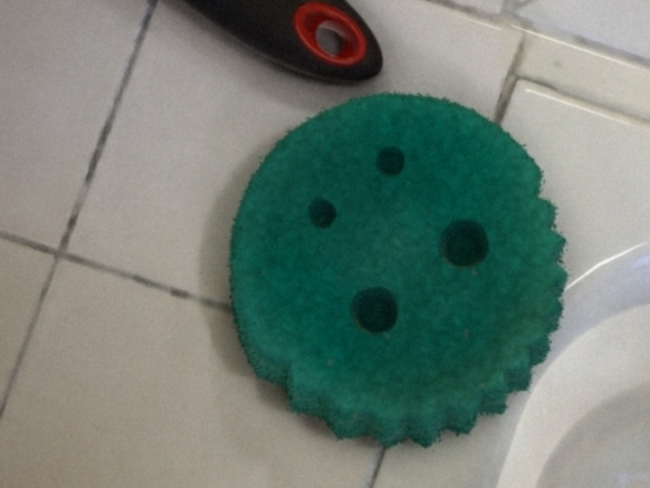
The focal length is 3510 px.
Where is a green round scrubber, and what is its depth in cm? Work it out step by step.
Position in the image: (403, 280)
Edge pixels: (371, 438), (425, 95)
Size in the image = sqrt((425 - 371)^2 + (438 - 95)^2) = 347 px
Real size ≈ 10.2 cm
Distance from the camera = focal length * real size / size in the image = 3510 * 10.2 / 347 = 103.2 cm
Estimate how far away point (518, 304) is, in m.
1.019
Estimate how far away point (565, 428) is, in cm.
120.6
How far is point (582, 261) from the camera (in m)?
1.060
